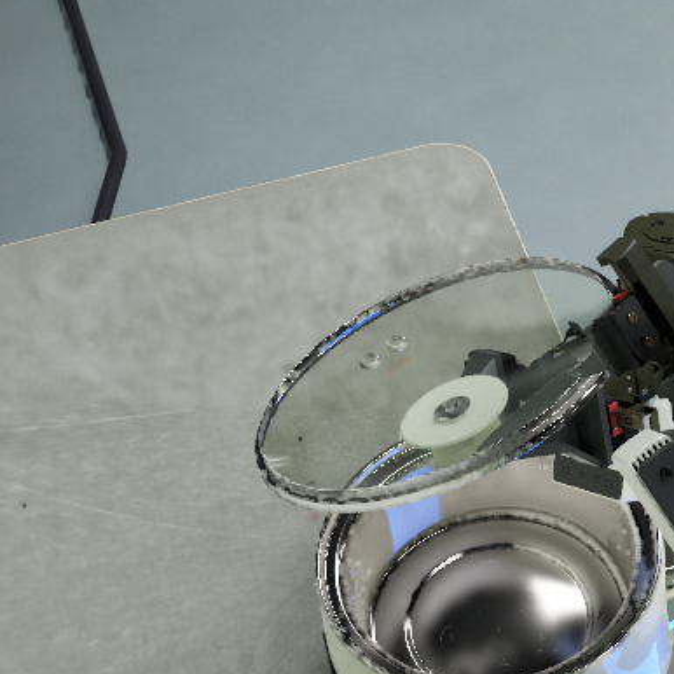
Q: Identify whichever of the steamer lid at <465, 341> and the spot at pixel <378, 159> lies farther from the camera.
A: the spot at pixel <378, 159>
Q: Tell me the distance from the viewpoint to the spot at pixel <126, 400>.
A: 1.37 m
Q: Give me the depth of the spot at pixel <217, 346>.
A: 1.40 m
